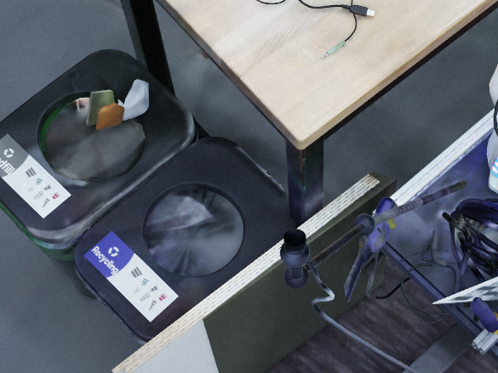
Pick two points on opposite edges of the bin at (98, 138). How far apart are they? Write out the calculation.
Physical size: about 17.4 cm
Edges: (89, 97), (112, 178)
Size in pixels = sqrt((112 - 89)^2 + (178 - 97)^2) = 84 px
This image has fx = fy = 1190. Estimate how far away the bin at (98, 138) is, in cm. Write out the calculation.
Distance = focal length * physical size / size in pixels = 1190 * 17.4 / 84 = 246.5 cm
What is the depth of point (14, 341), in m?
2.83
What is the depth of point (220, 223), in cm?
241.0
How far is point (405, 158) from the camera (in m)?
2.99
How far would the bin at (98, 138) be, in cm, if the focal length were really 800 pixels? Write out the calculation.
Distance = focal length * physical size / size in pixels = 800 * 17.4 / 84 = 165.7 cm
